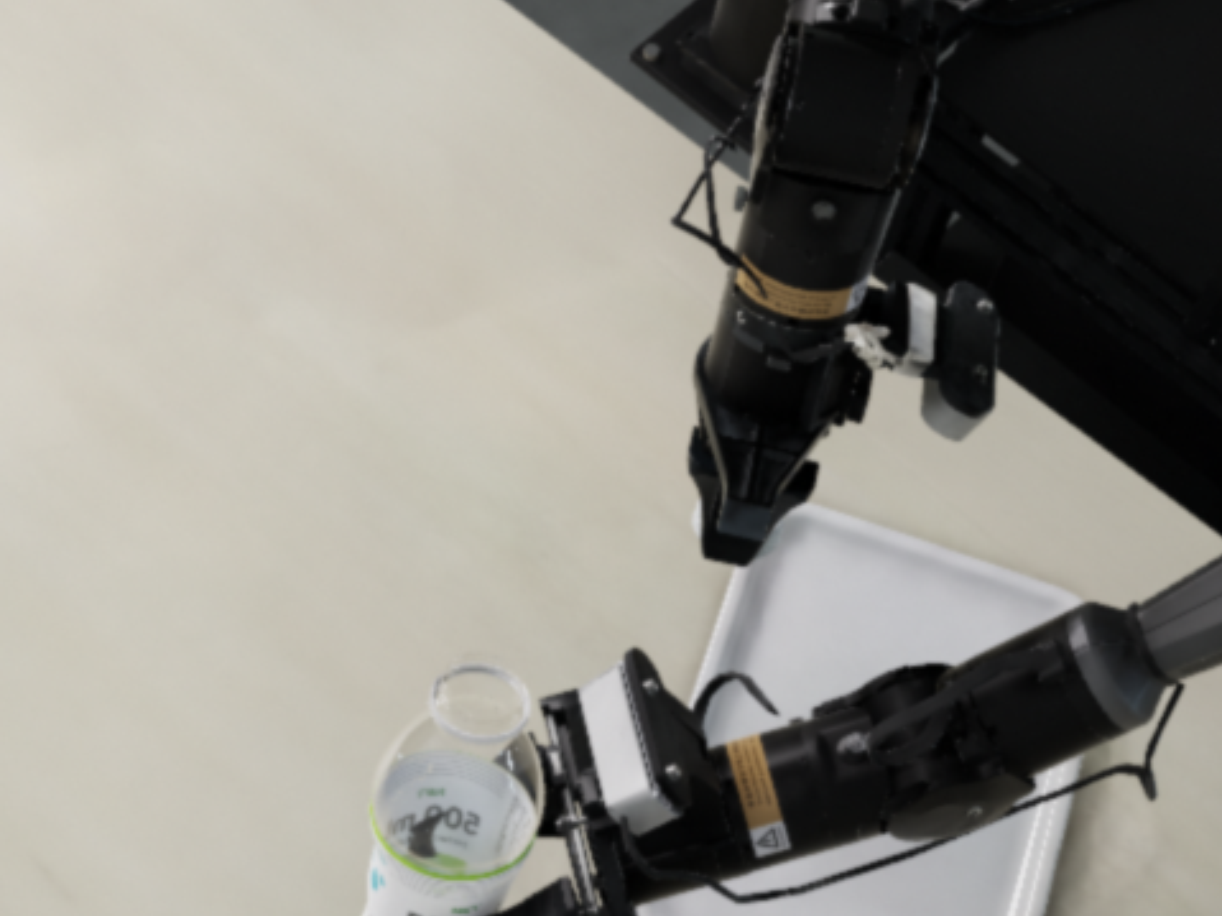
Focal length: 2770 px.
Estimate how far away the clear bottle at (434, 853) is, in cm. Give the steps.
Actual size ≈ 6.2 cm
Edge pixels: (375, 838), (517, 874)
Size in the image = √((517 − 375)² + (874 − 838)²) = 146 px
Distance from the camera = focal length × actual size ÷ size in the image = 2770 × 6.2 ÷ 146 = 117.6 cm
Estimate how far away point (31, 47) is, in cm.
155.5
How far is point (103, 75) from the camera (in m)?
1.551
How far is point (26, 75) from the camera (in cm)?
154.4
